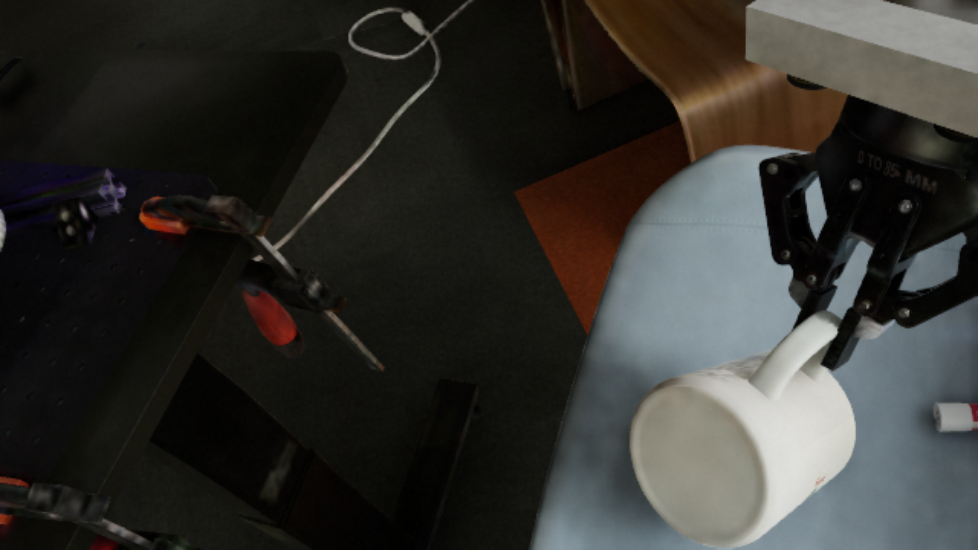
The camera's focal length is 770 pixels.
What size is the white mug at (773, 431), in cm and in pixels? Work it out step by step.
Actual size ~ 13.2 cm
Edge pixels: (643, 490), (847, 398)
Size in pixels = sqrt((847 - 643)**2 + (490 - 398)**2) = 224 px
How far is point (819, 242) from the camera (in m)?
0.406
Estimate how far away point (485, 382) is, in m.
1.300
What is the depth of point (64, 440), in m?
0.482
